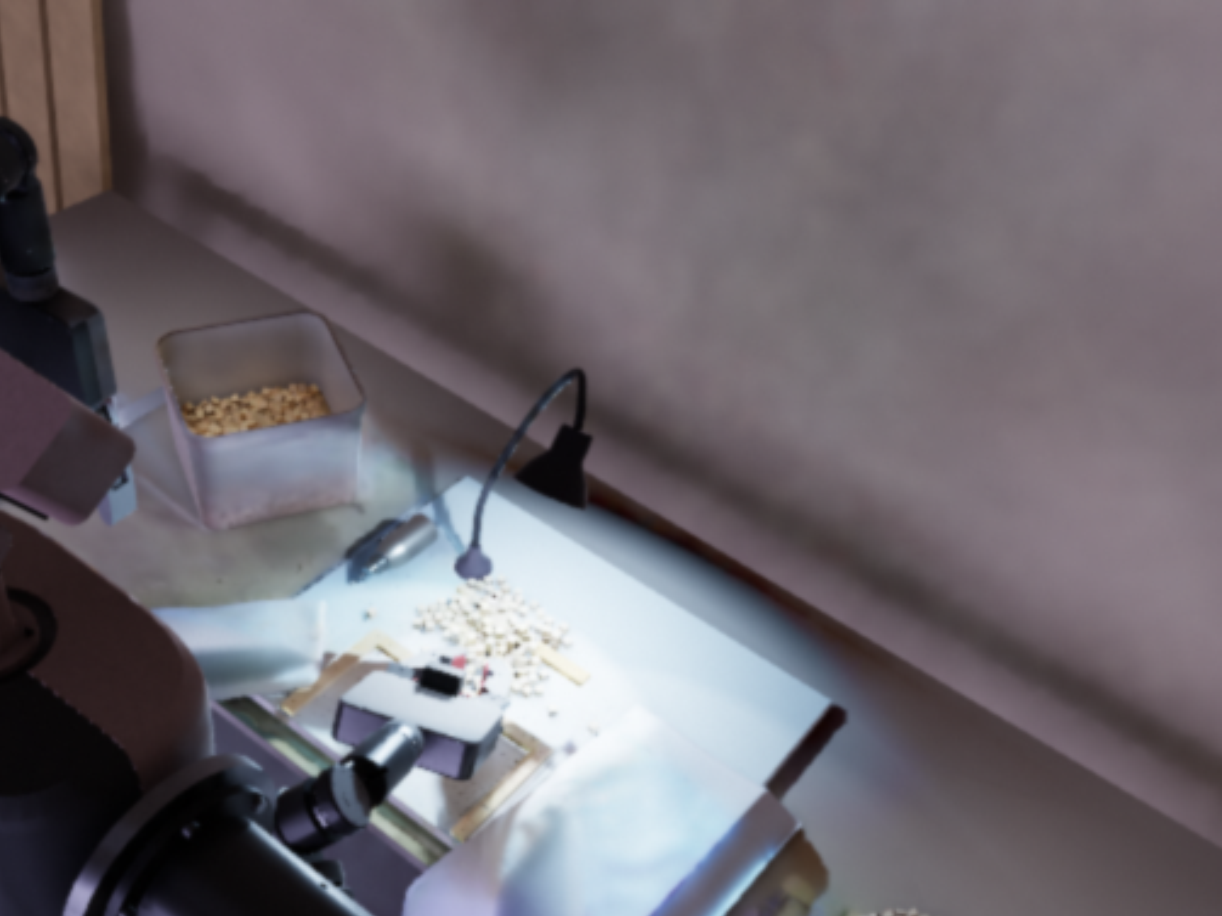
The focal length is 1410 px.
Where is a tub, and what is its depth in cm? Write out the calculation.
Position in the image: (244, 397)
Opposite edges: (247, 318), (291, 517)
Apparent span = √((291 - 247)² + (517 - 318)²) = 204 px
Actual span ≈ 26.9 cm
Depth = focal length · actual span / apparent span = 1410 · 26.9 / 204 = 185.9 cm
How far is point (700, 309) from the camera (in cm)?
189.4
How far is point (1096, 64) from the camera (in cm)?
141.6
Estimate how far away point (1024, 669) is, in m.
1.879
